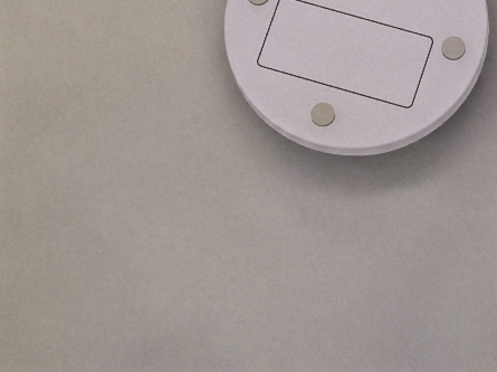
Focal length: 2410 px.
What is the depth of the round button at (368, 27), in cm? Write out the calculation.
True size ≈ 8.8 cm
Endpoints: (224, 27), (488, 27)
Apparent size = 488 − 224 = 264 px
Distance from the camera = focal length × true size ÷ apparent size = 2410 × 8.8 ÷ 264 = 80.3 cm
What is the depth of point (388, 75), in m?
0.79
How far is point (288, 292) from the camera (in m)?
0.81
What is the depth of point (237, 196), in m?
0.83
